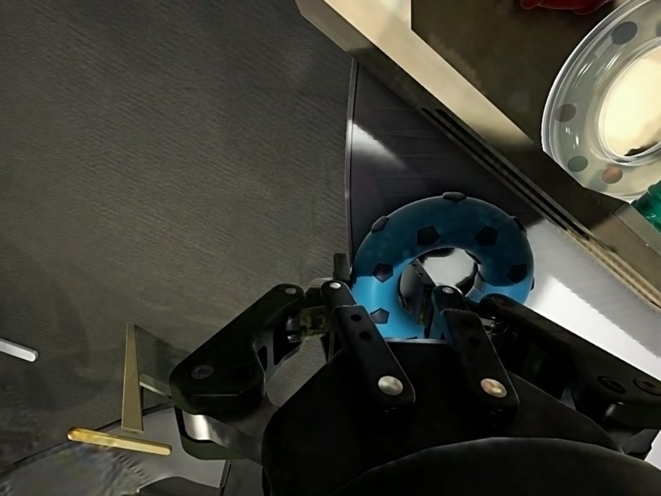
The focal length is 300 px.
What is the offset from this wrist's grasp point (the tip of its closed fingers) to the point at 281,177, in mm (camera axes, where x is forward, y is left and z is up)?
(1036, 223, 300)

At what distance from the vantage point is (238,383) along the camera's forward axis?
0.07 metres

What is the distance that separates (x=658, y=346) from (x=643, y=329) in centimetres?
2.2

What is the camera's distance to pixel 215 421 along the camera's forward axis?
75 millimetres

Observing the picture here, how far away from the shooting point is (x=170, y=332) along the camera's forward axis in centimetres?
157.7

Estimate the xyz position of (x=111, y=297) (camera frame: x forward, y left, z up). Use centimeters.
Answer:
(148.2, 109.2, -24.6)

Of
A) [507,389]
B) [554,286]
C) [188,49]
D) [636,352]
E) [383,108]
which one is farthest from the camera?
[188,49]

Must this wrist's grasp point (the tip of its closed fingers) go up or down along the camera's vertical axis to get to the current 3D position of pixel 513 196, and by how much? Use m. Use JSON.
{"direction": "up", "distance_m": 0.040}

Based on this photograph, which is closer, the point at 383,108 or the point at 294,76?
the point at 383,108

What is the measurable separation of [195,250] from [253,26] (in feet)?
2.98

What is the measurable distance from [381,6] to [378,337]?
0.09m

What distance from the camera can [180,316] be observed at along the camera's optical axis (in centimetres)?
152.7

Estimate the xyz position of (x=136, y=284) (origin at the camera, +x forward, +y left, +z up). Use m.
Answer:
(1.446, 0.943, -0.177)

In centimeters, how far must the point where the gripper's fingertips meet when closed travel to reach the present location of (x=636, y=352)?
19.5

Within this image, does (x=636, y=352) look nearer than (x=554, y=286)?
No

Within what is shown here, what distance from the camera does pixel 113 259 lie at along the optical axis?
1389mm

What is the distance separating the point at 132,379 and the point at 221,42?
136.9cm

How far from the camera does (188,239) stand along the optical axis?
1.34 m

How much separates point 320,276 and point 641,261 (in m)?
1.31

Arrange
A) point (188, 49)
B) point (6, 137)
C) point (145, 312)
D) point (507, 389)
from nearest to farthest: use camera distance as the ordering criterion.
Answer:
point (507, 389)
point (188, 49)
point (6, 137)
point (145, 312)

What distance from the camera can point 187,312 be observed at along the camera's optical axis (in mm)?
1517

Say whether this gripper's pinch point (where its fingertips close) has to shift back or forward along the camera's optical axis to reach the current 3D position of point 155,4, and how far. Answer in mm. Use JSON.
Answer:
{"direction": "forward", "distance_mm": 797}

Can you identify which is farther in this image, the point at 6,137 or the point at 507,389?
the point at 6,137

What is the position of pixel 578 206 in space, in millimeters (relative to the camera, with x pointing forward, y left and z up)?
(104, -87, 14)

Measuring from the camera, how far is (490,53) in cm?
12.6

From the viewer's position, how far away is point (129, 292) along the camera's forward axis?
4.812 feet

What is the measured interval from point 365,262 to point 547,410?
0.09 m
